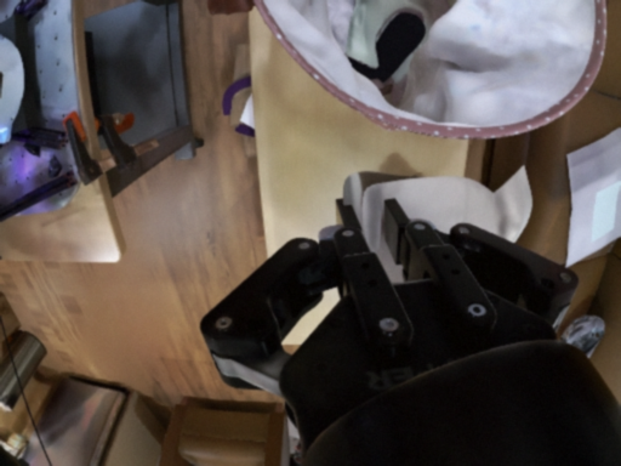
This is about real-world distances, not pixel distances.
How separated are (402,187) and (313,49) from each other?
152 millimetres

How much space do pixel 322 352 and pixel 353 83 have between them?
0.250 metres

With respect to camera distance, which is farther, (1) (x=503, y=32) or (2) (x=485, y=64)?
(2) (x=485, y=64)

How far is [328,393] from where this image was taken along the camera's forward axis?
68mm

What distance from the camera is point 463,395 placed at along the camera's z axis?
38mm

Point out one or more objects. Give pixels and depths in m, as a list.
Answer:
- black strip (402, 27): 0.460 m

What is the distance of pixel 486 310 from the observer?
7.7 cm

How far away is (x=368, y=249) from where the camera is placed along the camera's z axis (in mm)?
116

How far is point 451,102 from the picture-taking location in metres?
0.309

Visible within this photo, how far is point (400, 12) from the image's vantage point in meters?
0.455

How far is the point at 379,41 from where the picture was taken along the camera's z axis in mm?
477

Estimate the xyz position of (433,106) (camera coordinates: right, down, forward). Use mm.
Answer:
(158, -163, 368)

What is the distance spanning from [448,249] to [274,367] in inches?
2.72

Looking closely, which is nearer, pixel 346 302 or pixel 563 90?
pixel 346 302

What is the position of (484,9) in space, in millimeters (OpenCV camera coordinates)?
(178, -229, 237)

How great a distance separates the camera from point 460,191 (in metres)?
0.173

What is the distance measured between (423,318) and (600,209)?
1115mm

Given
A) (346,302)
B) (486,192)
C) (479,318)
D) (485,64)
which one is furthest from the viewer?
(485,64)
